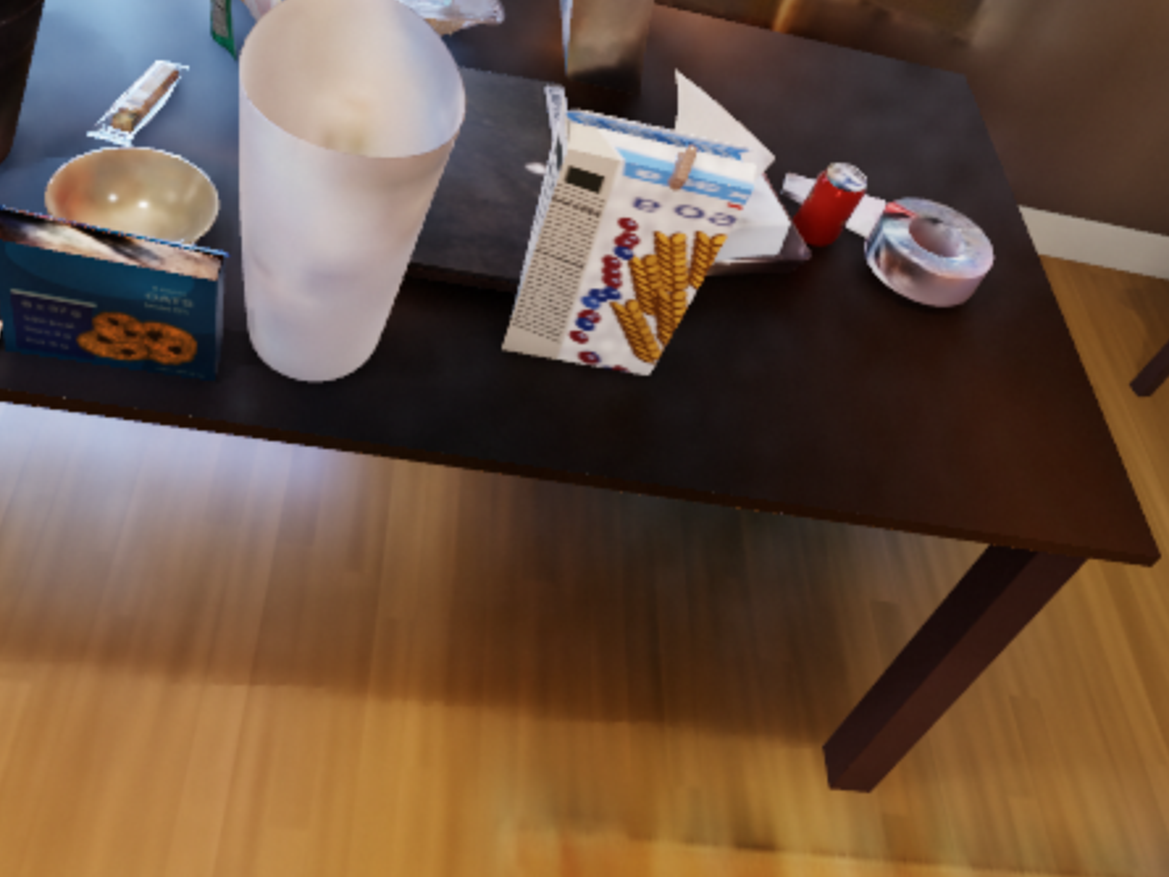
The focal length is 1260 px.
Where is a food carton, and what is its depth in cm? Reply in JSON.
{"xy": [629, 211], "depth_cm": 121.4}
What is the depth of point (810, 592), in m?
2.201
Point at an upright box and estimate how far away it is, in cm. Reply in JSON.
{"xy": [153, 290], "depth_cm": 113.9}
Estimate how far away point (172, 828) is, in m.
1.645
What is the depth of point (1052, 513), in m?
1.413
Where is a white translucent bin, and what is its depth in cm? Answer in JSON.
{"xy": [363, 77], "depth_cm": 124.0}
